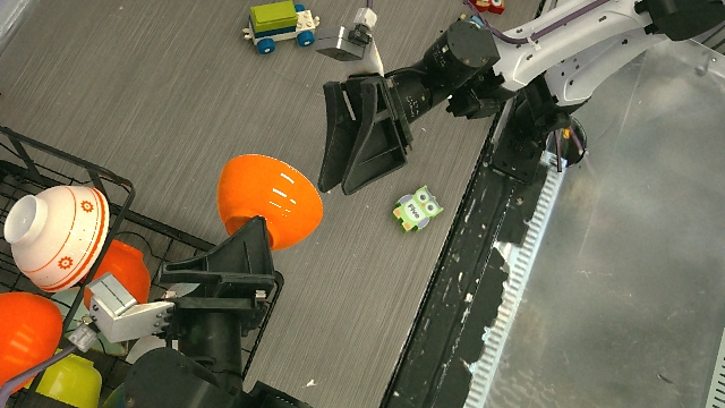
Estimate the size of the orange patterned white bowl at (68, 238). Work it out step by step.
Physical size ~ 9.7 cm
Opposite edges: (12, 253), (108, 221)
Size in the image = sqrt((108 - 12)**2 + (253 - 221)**2) = 101 px
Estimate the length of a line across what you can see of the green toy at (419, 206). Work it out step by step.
Physical size ~ 6.5 cm
Opposite edges: (399, 222), (433, 196)
Size in the image = sqrt((433 - 399)**2 + (222 - 196)**2) = 43 px
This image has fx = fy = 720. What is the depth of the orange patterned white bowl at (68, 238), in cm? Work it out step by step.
Distance from the camera = focal length * physical size / size in the image = 720 * 9.7 / 101 = 69.1 cm
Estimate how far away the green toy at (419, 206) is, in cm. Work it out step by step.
Distance from the camera = focal length * physical size / size in the image = 720 * 6.5 / 43 = 108.8 cm
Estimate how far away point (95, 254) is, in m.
0.708
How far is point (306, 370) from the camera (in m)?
0.988
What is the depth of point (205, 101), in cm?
106.9
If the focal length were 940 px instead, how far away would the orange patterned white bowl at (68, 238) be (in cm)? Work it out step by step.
Distance from the camera = focal length * physical size / size in the image = 940 * 9.7 / 101 = 90.3 cm
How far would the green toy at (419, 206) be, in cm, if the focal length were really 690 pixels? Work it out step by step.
Distance from the camera = focal length * physical size / size in the image = 690 * 6.5 / 43 = 104.3 cm
